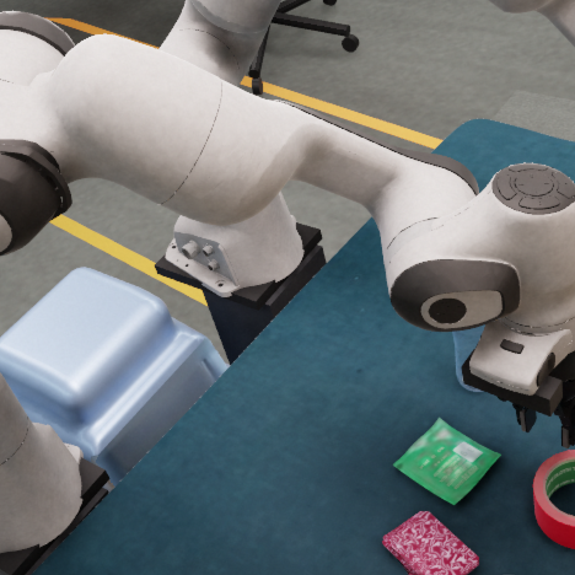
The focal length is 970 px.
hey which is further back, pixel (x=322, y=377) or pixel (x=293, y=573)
Probably pixel (x=322, y=377).
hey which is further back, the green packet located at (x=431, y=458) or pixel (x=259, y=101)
Probably the green packet located at (x=431, y=458).
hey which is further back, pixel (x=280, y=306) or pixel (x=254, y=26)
Probably pixel (x=280, y=306).
